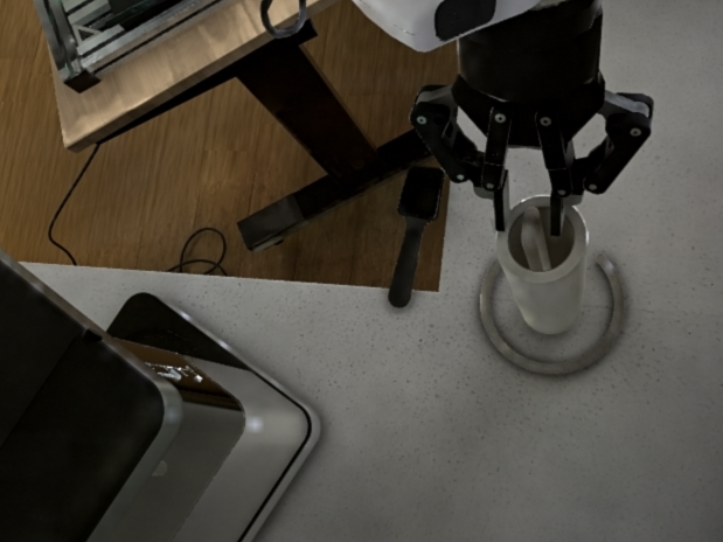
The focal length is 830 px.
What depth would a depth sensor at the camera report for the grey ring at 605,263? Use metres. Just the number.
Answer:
0.81
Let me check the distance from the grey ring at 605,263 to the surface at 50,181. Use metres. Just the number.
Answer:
1.71
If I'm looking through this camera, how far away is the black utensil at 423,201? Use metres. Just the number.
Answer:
0.88
